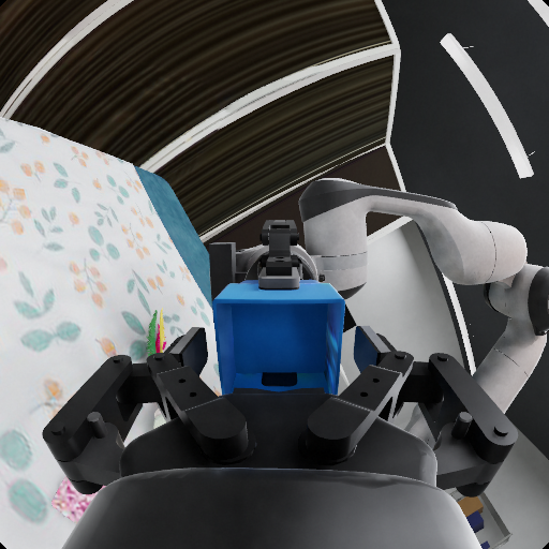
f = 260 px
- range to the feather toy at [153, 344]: 30.1 centimeters
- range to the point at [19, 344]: 14.3 centimeters
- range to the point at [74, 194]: 30.2 centimeters
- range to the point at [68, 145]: 31.8 centimeters
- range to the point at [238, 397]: 7.9 centimeters
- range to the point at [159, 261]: 47.5 centimeters
